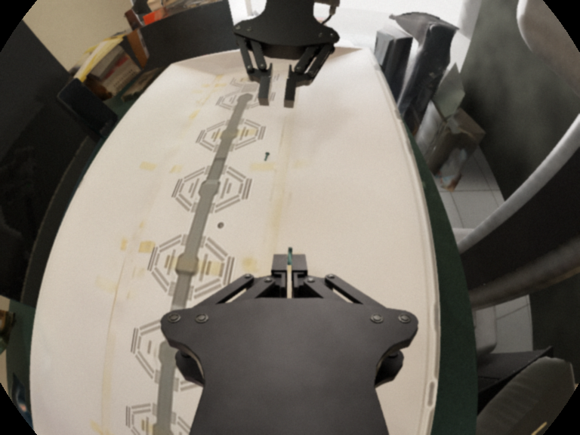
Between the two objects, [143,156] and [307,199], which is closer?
[307,199]

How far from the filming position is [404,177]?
0.584 ft

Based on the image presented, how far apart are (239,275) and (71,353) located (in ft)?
0.727

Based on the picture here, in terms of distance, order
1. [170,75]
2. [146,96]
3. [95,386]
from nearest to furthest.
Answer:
[95,386]
[146,96]
[170,75]

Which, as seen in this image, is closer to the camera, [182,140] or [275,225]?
[275,225]

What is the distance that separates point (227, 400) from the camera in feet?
0.132

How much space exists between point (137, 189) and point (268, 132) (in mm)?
175

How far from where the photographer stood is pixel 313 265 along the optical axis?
17.3cm

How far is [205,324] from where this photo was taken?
67 mm

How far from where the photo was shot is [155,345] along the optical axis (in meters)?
0.156

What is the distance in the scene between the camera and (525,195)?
23.4 centimetres

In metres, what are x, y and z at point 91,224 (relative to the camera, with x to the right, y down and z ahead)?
(-0.237, 0.009, 0.201)

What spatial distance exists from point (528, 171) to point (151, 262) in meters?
1.712

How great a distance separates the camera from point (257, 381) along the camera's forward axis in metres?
0.047

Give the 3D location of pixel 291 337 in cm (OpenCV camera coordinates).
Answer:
(0.1, 3.6, 6.3)

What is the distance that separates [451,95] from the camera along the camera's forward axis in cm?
93.6

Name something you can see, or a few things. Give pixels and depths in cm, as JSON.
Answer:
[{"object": "yellow white package", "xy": [85, 69], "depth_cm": 32.9}, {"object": "black smartphone", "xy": [86, 103], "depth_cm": 30.5}]

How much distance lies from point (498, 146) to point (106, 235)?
194.9 centimetres
